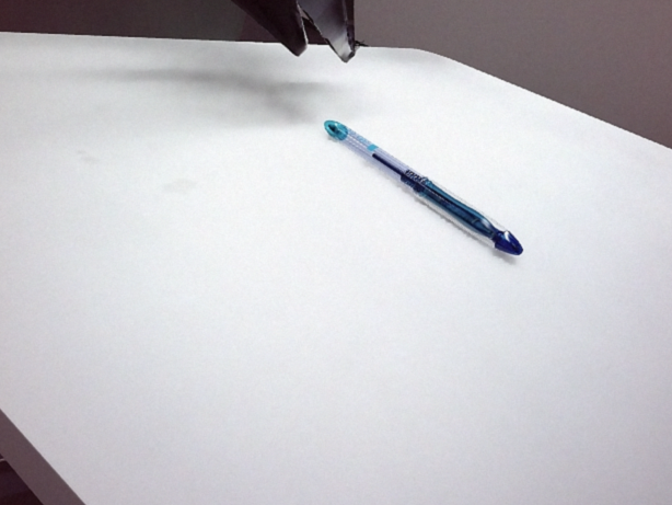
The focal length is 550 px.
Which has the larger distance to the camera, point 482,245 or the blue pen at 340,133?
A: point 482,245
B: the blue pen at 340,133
B
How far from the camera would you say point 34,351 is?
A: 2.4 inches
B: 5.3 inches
B
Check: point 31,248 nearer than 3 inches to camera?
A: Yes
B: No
B
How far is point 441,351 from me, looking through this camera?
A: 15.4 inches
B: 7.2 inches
B
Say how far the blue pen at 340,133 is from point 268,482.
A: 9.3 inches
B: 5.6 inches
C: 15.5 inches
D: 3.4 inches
A
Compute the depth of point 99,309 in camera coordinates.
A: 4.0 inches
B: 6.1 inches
B
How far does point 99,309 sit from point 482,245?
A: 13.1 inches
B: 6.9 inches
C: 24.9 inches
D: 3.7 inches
B
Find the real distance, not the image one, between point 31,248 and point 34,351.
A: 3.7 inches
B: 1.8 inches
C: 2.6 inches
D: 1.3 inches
B
